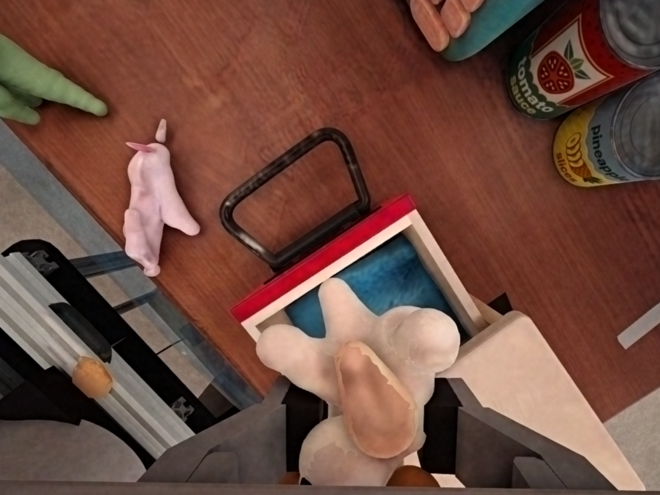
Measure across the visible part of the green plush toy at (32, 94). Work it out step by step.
Physical size ≈ 4.1 cm
Edges: (16, 120), (50, 68)
Size in pixels = √((50 - 16)² + (120 - 68)²) = 62 px
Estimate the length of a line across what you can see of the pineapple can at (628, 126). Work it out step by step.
Physical size ≈ 6.4 cm
Edges: (612, 92), (653, 179)
Size in pixels = √((653 - 612)² + (179 - 92)²) = 96 px
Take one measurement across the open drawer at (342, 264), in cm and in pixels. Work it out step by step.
Physical size ≈ 11.1 cm
Edges: (242, 324), (421, 218)
Size in pixels = √((421 - 242)² + (324 - 218)²) = 208 px
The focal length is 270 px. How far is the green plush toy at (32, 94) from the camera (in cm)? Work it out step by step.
Depth = focal length · physical size / size in pixels = 270 · 4.1 / 62 = 17.9 cm
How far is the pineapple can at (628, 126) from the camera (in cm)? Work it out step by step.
Depth = focal length · physical size / size in pixels = 270 · 6.4 / 96 = 18.0 cm
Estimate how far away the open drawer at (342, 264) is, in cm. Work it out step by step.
Depth = focal length · physical size / size in pixels = 270 · 11.1 / 208 = 14.4 cm
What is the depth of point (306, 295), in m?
0.19
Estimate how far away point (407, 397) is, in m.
0.06
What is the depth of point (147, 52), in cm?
19.6
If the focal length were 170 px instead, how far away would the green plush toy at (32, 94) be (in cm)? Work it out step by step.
Depth = focal length · physical size / size in pixels = 170 · 4.1 / 62 = 11.2 cm
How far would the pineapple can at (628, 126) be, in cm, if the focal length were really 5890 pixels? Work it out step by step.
Depth = focal length · physical size / size in pixels = 5890 · 6.4 / 96 = 392.7 cm
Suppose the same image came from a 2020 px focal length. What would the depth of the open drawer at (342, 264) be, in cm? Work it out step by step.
Depth = focal length · physical size / size in pixels = 2020 · 11.1 / 208 = 107.8 cm
